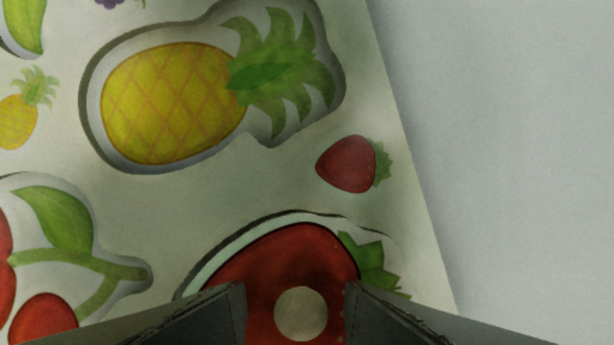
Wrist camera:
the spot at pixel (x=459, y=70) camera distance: 98 millimeters
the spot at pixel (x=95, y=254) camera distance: 97 millimeters
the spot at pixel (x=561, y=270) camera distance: 100 millimeters
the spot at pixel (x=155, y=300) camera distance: 93 millimeters
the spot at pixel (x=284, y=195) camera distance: 92 millimeters
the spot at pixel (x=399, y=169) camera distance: 91 millimeters
